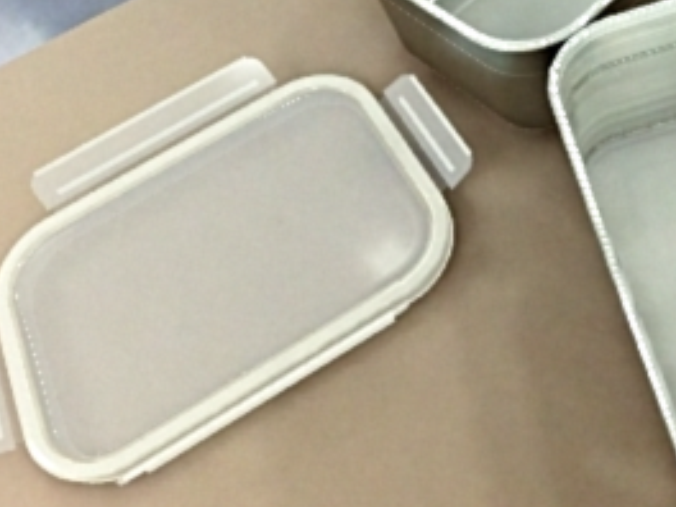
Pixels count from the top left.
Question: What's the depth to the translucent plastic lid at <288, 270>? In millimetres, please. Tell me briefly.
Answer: Close to 261 mm.

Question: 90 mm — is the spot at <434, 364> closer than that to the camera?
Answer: nope

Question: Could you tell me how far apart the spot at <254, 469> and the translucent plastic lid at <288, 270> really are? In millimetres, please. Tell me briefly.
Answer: My estimate is 81 mm.

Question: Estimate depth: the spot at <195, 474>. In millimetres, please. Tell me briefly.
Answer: The camera is 246 mm from the spot at <195, 474>.

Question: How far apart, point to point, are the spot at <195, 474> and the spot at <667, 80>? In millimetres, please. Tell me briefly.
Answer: ~243 mm

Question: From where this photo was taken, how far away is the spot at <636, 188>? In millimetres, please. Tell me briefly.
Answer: Its depth is about 221 mm.

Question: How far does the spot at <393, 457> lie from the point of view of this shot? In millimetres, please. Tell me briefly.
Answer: Depth: 215 mm.

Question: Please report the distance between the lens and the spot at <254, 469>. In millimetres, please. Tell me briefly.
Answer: Roughly 236 mm.

